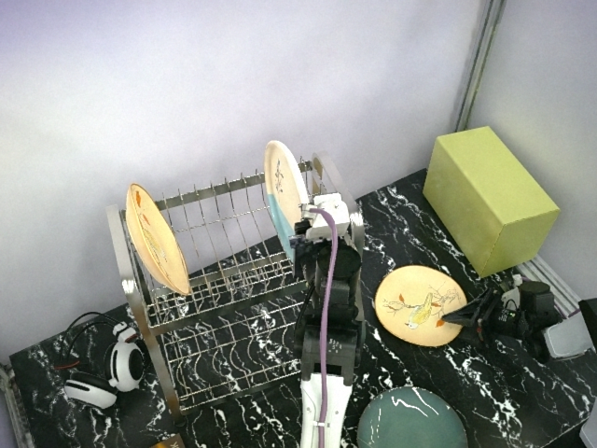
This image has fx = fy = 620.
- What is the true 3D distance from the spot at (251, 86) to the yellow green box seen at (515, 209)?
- 24.2 inches
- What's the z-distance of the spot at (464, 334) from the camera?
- 52.9 inches
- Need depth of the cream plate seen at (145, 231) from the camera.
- 39.9 inches
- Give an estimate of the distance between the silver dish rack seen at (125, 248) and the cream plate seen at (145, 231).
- 1.7 inches
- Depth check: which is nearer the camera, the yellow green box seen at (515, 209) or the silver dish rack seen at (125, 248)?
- the silver dish rack
